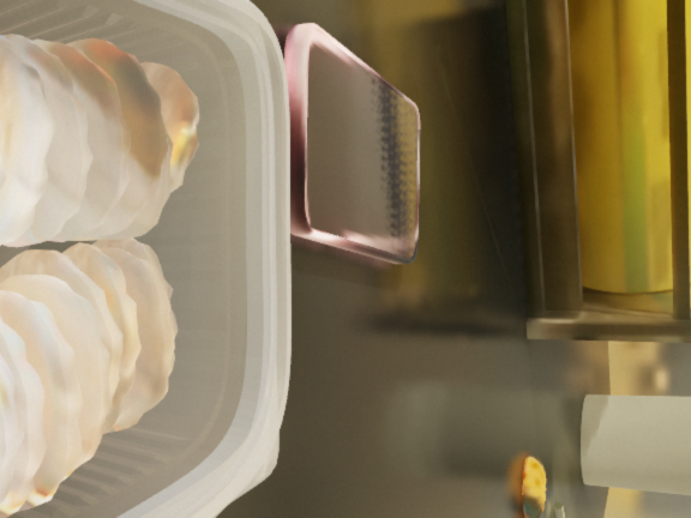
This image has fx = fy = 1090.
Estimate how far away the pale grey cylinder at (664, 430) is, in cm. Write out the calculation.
True size ≈ 10.4 cm
Endpoints: (663, 492), (665, 395)
Size in the image = √((665 − 663)² + (492 − 395)²) = 97 px
Distance = focal length × true size / size in the image = 1090 × 10.4 / 97 = 116.9 cm
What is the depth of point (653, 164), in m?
0.85
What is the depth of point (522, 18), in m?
0.79
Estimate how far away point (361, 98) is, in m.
0.46
